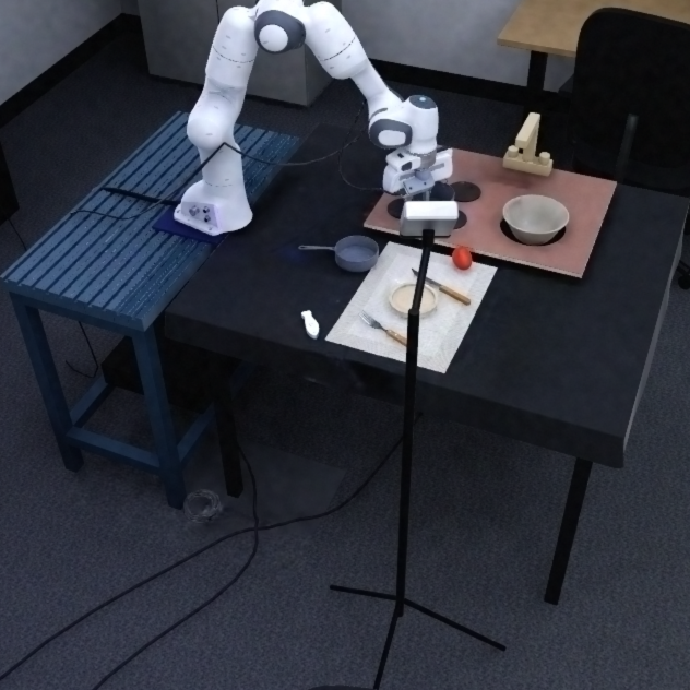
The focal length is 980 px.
What depth would a depth sensor at the camera report for the white placemat at [368, 337]? Round it.
Depth: 2.4 m.
Q: distance between the gray pan at [366, 251] and the white placemat at [368, 337]? Round it.
I get 0.3 m.
the depth at pixel [170, 604]? Round it.
Pixel [170, 604] sits about 2.8 m away.
please estimate depth for pixel [268, 281]
Round it.
I'd estimate 2.6 m.
What's the 3D distance pixel [170, 604] to the beige bowl at [539, 211]? Round it.
Around 1.5 m, point to point.
How far back from the lens is pixel [416, 531]? Round it.
Approximately 3.0 m.
From this vantage point, how far off is the gray pan at [366, 251]? Round it.
Depth: 2.7 m.
